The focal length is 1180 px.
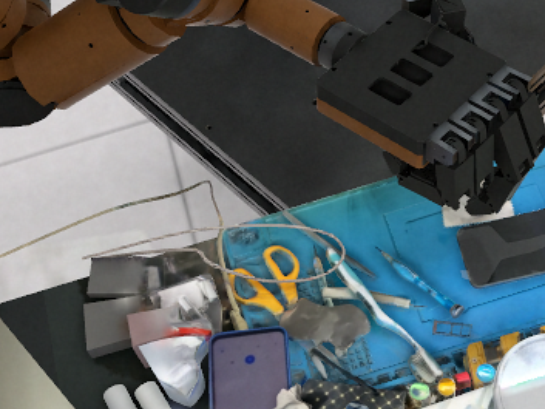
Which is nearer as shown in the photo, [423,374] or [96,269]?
[423,374]

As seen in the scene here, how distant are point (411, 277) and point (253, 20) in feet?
1.046

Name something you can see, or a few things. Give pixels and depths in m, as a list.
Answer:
- blue cased mobile phone (235,406): 1.157 m
- grey rectangular box (121,272): 1.281 m
- small white plastic bottle (155,395): 1.183 m
- round grey rimmed mirror (539,400): 1.017 m

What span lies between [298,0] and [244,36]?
76.8 cm

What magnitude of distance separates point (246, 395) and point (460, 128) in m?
0.363

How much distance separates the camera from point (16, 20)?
3.869 feet

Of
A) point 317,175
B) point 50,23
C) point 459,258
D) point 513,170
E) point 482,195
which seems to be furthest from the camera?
point 317,175

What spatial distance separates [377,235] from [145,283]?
25.4 cm

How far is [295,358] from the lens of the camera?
3.948 ft

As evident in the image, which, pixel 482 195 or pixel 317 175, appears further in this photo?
pixel 317 175

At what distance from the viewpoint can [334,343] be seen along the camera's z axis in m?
1.188

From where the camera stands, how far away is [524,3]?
70.14 inches

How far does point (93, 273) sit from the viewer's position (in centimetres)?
128.6

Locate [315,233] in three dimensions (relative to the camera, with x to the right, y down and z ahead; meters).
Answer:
(0.047, 0.032, 1.269)

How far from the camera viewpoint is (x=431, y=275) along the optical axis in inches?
48.32

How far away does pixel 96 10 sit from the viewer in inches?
43.27

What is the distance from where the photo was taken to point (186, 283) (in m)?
1.254

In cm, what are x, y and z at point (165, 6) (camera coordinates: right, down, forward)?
(-9.3, -17.2, 102.4)
